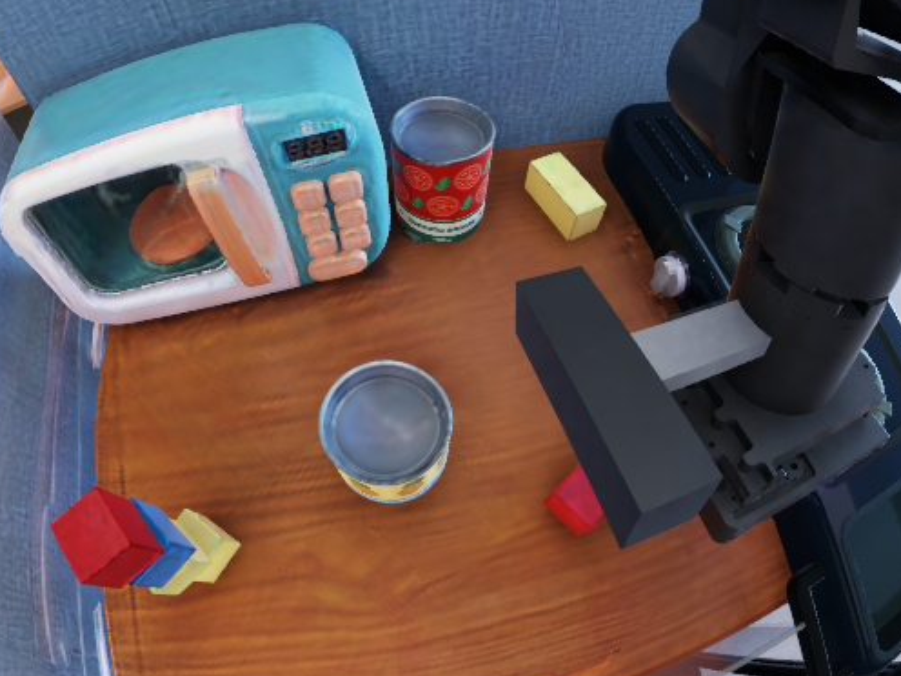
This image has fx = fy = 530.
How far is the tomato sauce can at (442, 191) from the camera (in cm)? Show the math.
True size ≈ 10.3 cm
Edges: (442, 96), (442, 243)
Apparent size = 243 - 96 = 147 px
Depth = focal length × true size / apparent size = 530 × 10.3 / 147 = 37.1 cm
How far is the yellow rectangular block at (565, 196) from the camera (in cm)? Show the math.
True size ≈ 6.8 cm
Edges: (536, 160), (593, 230)
Apparent size = √((593 - 536)² + (230 - 160)²) = 90 px
Depth = focal length × true size / apparent size = 530 × 6.8 / 90 = 40.0 cm
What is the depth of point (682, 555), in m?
0.259
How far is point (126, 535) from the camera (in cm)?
16.3
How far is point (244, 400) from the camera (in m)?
0.315
